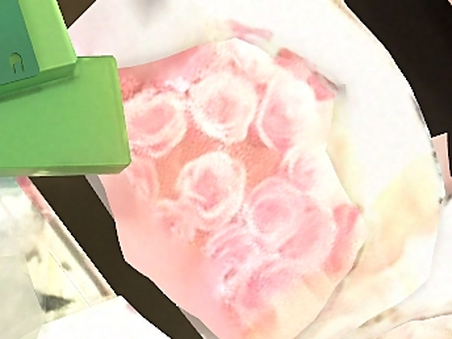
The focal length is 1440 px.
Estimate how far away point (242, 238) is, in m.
1.471
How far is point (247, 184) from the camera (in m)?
1.470
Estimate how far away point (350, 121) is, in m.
1.495
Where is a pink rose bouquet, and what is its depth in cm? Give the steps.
Pixel: (221, 187)
Opposite edges: (122, 251), (375, 36)
Apparent size = √((375 − 122)² + (251 − 36)²) = 332 px
True size ≈ 34.0 cm
Depth = focal length × true size / apparent size = 1440 × 34.0 / 332 = 147.5 cm
